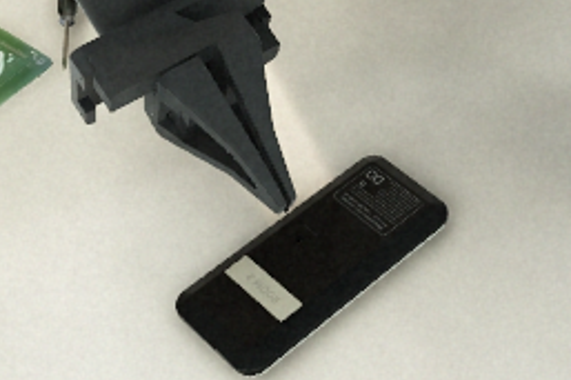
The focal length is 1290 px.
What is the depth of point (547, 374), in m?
0.57
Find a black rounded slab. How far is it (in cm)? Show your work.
Location: (294, 283)
Edges: (207, 344), (413, 179)
Size in pixels = √((413 - 207)² + (344 - 179)²) = 264 px
Real size ≈ 12.6 cm
Distance from the camera = focal length × real size / size in pixels = 1290 × 12.6 / 264 = 61.6 cm
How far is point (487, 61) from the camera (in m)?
0.71
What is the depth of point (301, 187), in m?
0.65
